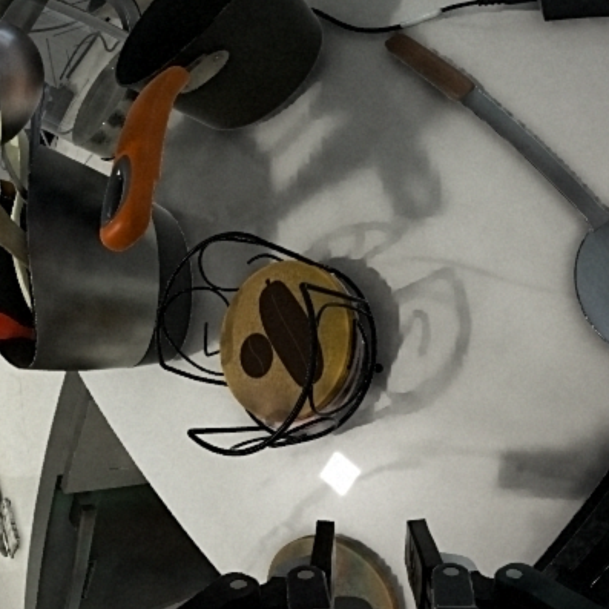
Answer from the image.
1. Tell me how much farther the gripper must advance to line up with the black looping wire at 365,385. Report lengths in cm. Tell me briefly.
9.0 centimeters more.
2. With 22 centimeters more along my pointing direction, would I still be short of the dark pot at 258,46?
No.
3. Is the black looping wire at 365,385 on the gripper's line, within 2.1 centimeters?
No.
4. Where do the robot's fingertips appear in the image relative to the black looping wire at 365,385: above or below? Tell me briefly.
In the image, the robot's fingertips are below the black looping wire at 365,385.
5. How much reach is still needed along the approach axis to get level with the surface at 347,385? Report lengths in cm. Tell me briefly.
About 9.0 centimeters.
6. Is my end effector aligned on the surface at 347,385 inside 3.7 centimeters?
No.
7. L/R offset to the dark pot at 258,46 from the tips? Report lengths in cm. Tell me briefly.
Maybe 7.5 centimeters to the left.
